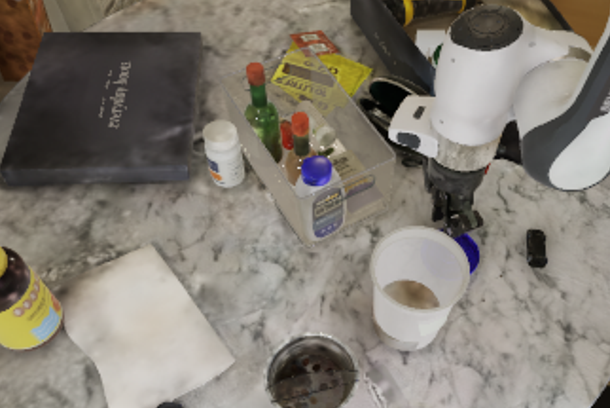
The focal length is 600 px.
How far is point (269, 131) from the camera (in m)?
0.876
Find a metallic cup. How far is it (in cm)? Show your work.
Pixel: (302, 399)
Edge pixels: (276, 345), (344, 406)
Size in pixels = sqrt((344 - 276)**2 + (406 - 345)**2) = 91 px
Physical size ~ 9.9 cm
Depth = focal length * physical size / size in pixels = 600 * 9.9 / 91 = 65.3 cm
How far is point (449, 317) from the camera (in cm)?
82.4
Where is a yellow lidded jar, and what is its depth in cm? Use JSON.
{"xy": [17, 295], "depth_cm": 67.5}
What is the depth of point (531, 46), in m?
0.599
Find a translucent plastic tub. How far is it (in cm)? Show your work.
Pixel: (406, 257)
Edge pixels: (373, 288), (465, 288)
Size in pixels = 465 - 373 = 92 px
Physical size ~ 11.1 cm
Depth = focal length * physical size / size in pixels = 600 * 11.1 / 92 = 72.4 cm
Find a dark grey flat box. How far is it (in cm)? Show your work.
Pixel: (120, 95)
Edge pixels: (18, 109), (196, 109)
Size in pixels = 196 - 18 = 178 px
Physical size ~ 26.7 cm
Depth = focal length * physical size / size in pixels = 600 * 26.7 / 178 = 90.0 cm
